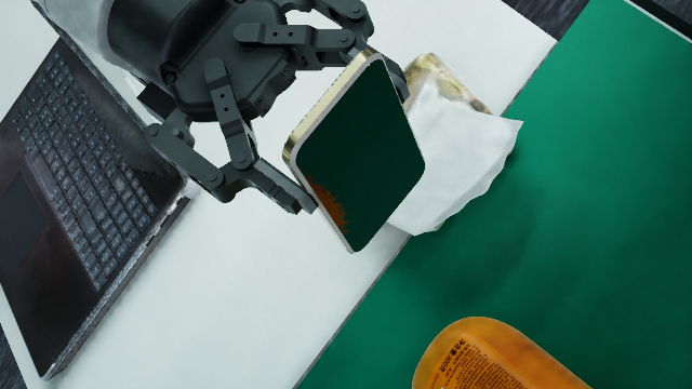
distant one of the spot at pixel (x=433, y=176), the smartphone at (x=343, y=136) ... the spot at pixel (x=433, y=176)
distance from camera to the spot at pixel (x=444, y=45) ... 99.3 cm
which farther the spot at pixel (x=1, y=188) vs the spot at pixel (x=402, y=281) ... the spot at pixel (x=1, y=188)
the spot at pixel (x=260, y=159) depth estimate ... 66.2 cm
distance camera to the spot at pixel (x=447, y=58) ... 98.6 cm
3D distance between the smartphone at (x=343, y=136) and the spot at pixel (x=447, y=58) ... 36.8 cm
